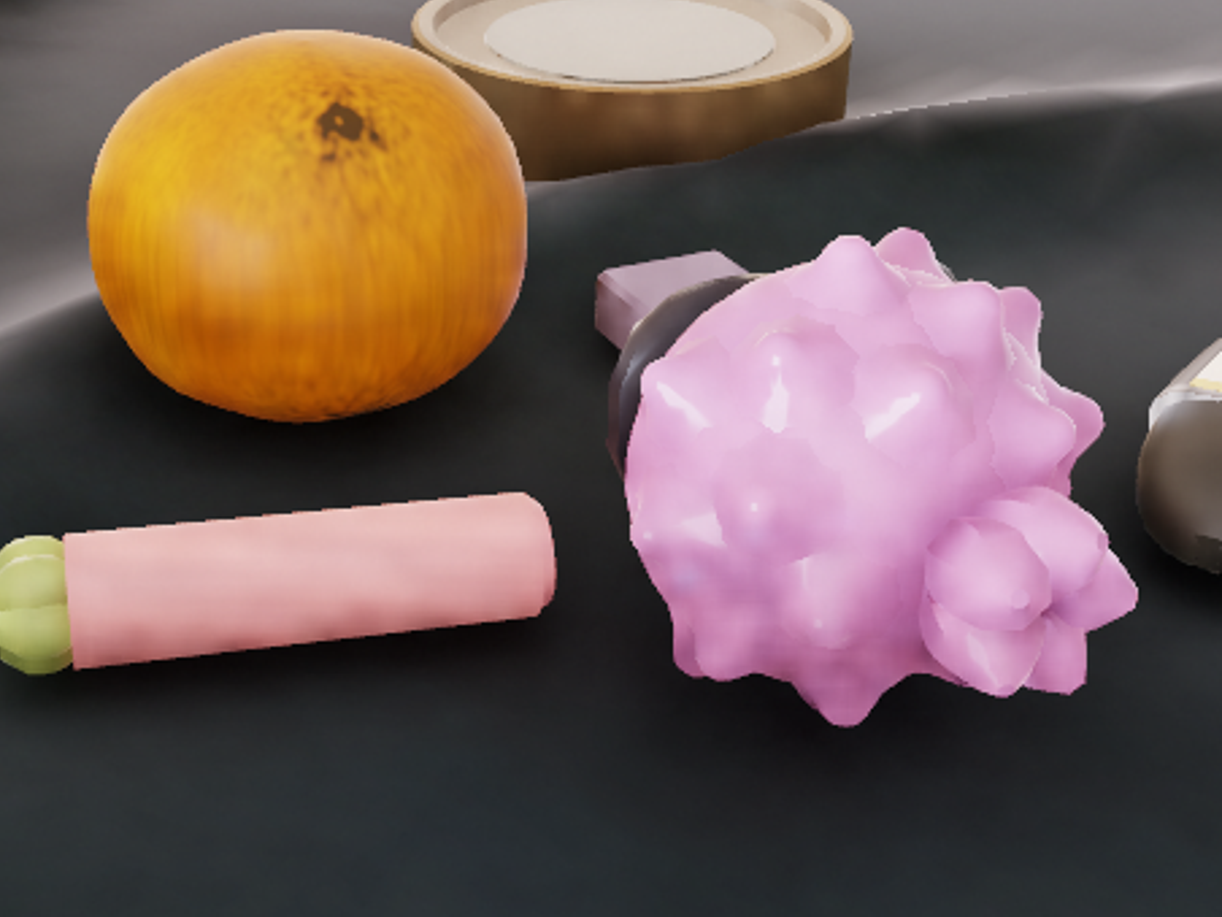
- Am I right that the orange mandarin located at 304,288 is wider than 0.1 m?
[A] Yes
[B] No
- [B] No
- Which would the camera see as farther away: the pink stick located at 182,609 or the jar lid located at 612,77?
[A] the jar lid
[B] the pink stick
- [A] the jar lid
